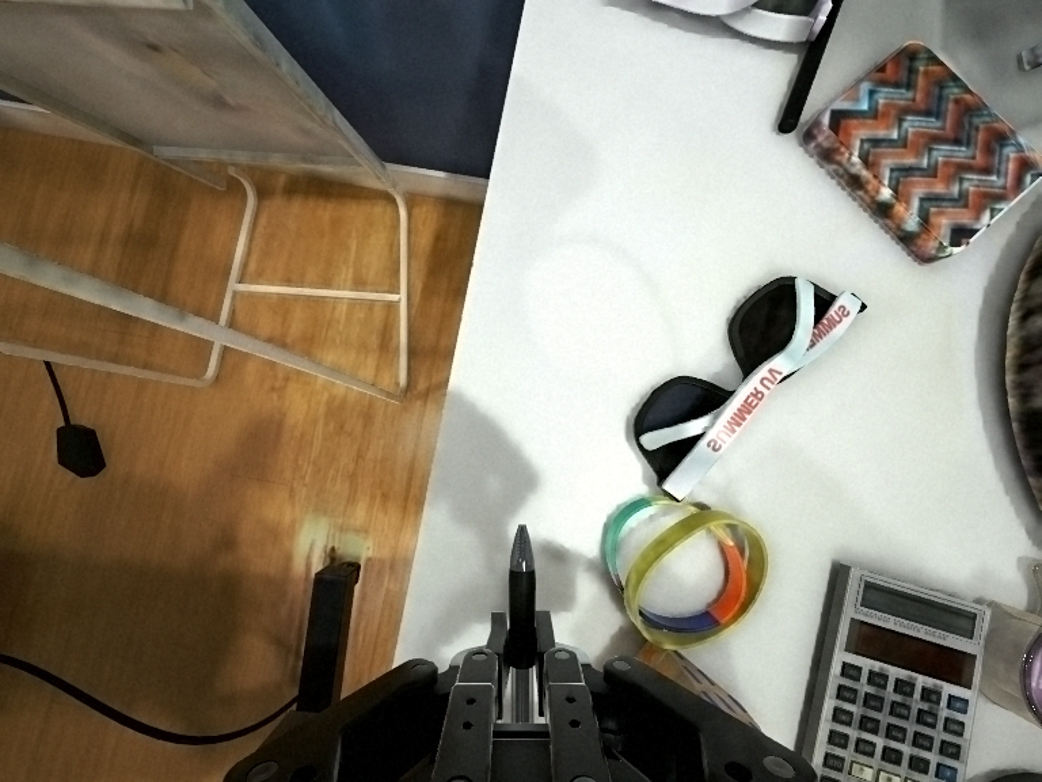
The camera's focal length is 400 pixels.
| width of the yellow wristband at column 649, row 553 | 73 millimeters |
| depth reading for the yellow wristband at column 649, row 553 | 189 millimeters |
